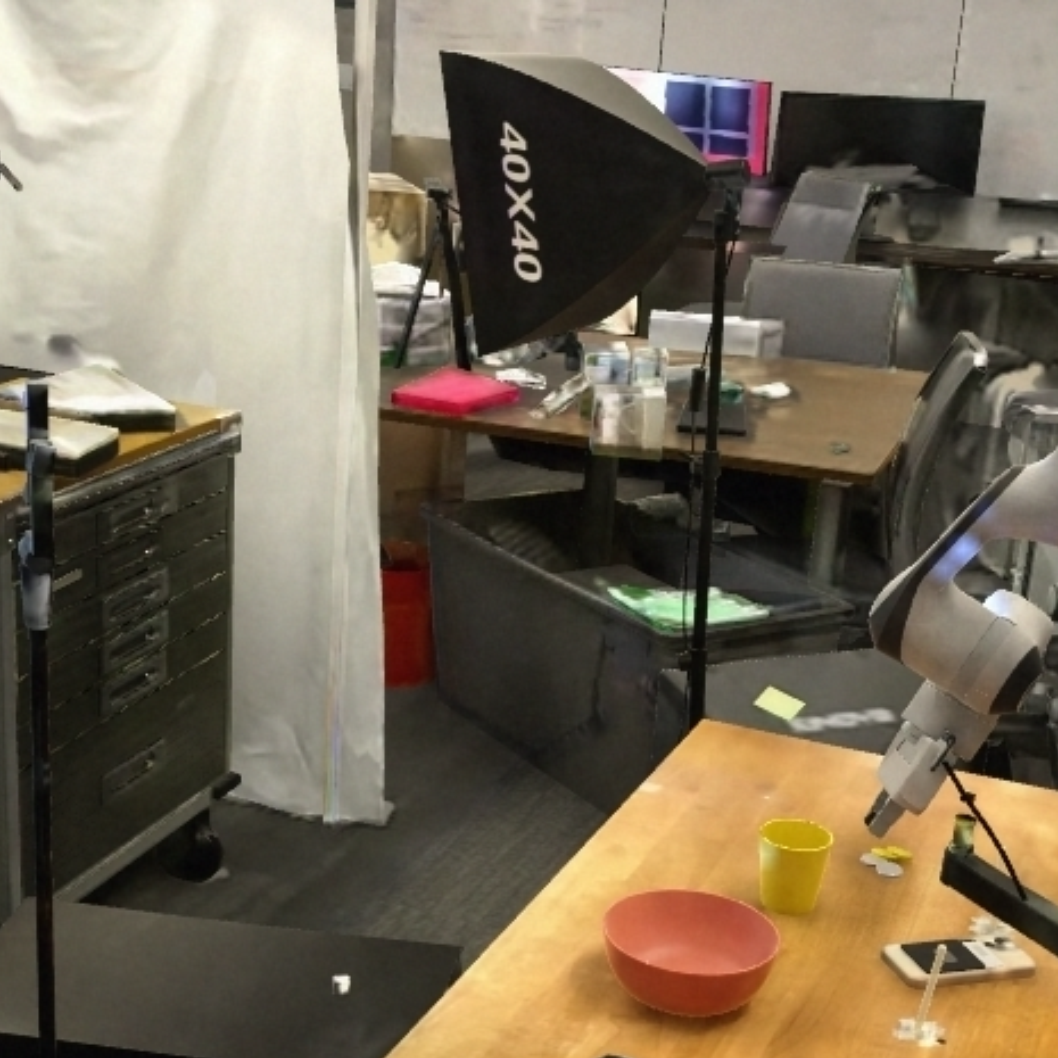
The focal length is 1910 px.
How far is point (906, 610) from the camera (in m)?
1.966
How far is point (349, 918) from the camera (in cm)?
353.5
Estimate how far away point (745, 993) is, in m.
1.783
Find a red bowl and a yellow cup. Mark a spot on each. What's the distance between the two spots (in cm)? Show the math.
Red bowl: at (679, 965), depth: about 189.1 cm
Yellow cup: at (806, 861), depth: about 198.0 cm
Offset across the image: about 16.8 cm
Depth offset = 198.0 - 189.1 = 8.9 cm
Straight-line distance = sqrt(offset across the image^2 + depth offset^2) = sqrt(16.8^2 + 8.9^2) = 19.0 cm
